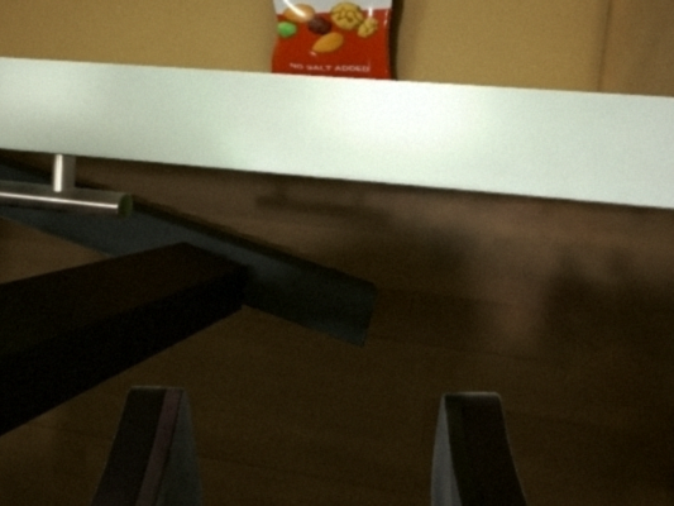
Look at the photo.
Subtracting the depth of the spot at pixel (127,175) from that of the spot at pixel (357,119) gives -32 inches.
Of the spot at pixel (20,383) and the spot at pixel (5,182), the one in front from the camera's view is the spot at pixel (5,182).
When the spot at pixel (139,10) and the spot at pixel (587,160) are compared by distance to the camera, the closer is the spot at pixel (587,160).
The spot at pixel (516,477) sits 3 inches from the camera.
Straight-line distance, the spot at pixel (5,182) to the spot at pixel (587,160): 11 inches.
